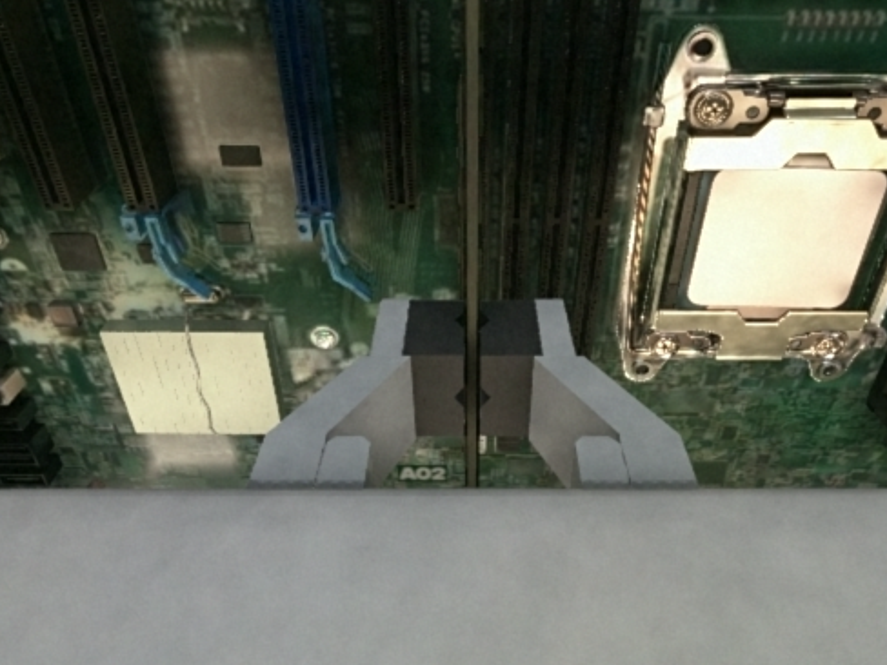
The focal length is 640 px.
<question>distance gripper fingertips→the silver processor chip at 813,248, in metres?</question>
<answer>0.099</answer>
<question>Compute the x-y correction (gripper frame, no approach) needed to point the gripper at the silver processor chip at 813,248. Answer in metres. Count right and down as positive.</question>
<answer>[0.087, 0.011]</answer>
